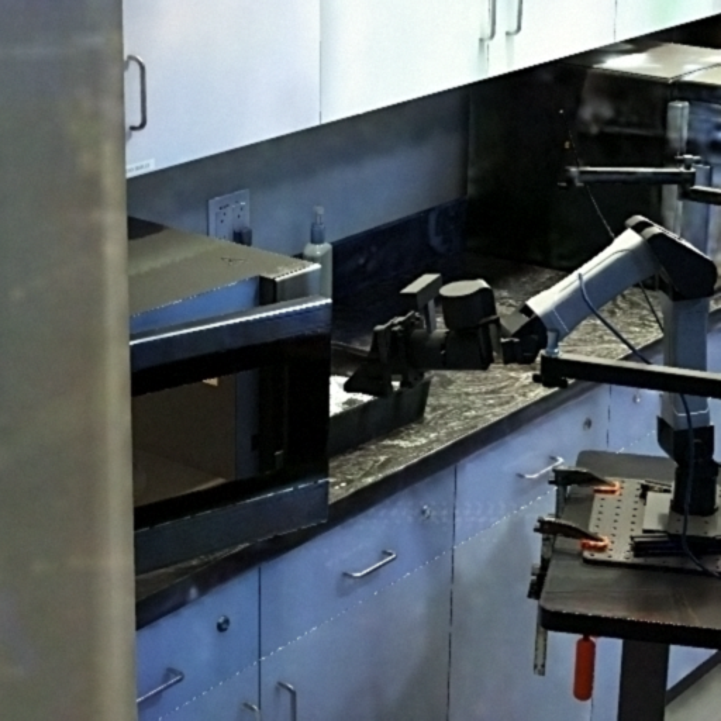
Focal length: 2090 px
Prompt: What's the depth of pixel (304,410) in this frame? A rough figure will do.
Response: 9 ft

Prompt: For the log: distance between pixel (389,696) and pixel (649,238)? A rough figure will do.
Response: 3 ft

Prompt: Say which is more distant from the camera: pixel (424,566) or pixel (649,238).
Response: pixel (424,566)

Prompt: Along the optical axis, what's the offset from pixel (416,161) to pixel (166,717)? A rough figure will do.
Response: -4 ft

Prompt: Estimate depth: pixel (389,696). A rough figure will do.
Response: 11 ft

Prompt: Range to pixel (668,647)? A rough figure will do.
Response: 10 ft

